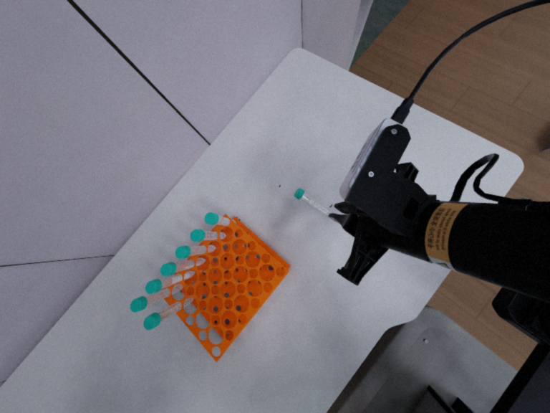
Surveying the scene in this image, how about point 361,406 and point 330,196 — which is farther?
point 361,406

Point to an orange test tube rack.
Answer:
(266, 285)

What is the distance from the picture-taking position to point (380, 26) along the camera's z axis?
1295 millimetres

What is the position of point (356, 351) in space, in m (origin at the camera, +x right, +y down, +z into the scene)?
(0.155, 0.276, 0.309)

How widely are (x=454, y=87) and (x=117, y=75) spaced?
6.030 ft

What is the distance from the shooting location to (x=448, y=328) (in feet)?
1.484

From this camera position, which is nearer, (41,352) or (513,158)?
(513,158)

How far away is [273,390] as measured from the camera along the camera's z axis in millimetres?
316

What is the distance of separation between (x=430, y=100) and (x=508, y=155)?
1192mm

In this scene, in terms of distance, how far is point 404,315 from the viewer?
30.9 centimetres

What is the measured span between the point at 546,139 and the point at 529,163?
19.5 centimetres

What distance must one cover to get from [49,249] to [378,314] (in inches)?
25.58

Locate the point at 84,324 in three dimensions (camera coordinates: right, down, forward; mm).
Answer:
(-460, 285, 393)

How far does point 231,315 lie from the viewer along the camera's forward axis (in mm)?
342

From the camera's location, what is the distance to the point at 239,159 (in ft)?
1.362

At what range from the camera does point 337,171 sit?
1.233 ft

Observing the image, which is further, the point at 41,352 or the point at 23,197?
the point at 41,352

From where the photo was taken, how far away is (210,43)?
0.992 feet
